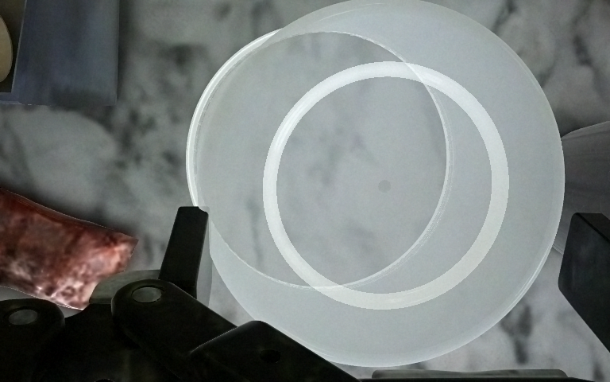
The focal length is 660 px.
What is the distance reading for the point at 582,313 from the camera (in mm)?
152

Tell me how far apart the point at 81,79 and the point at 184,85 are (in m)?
0.070

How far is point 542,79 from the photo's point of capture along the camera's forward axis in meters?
0.295

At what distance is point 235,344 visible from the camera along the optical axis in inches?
3.56

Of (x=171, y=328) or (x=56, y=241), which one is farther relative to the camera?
(x=56, y=241)

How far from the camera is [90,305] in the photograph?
0.380 ft

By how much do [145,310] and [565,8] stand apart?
25.5cm

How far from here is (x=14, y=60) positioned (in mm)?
270

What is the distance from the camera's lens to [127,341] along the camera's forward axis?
10.7cm

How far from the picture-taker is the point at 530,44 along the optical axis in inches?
11.54

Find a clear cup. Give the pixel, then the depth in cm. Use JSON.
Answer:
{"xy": [328, 182], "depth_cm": 15.3}

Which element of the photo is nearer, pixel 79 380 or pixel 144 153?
pixel 79 380

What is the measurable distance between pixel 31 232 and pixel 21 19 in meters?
0.086

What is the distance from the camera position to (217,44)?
0.281m

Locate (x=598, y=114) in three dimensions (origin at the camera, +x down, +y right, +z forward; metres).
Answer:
(-0.035, 0.132, 0.299)

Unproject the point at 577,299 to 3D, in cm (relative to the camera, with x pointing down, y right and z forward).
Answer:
(2.5, 6.4, 15.5)

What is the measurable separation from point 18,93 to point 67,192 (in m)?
0.124

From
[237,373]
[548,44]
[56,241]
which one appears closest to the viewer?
[237,373]
